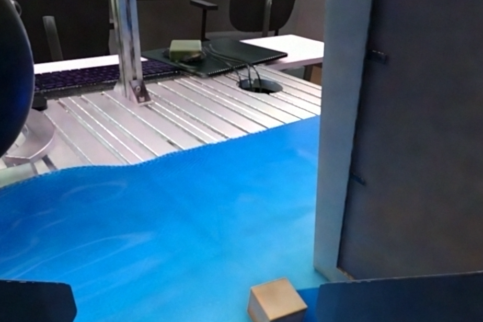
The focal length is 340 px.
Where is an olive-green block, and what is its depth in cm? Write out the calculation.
Position in the image: (182, 50)
Endpoints: (163, 51), (203, 51)
Size in the image = 203 − 163 = 40 px
Real size ≈ 9.6 cm
Distance from the camera = focal length × real size / size in the image = 340 × 9.6 / 40 = 81.6 cm
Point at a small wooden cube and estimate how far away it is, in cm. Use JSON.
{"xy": [287, 312], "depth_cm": 23.2}
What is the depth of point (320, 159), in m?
0.220
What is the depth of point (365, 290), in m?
0.071
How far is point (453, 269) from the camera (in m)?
0.183
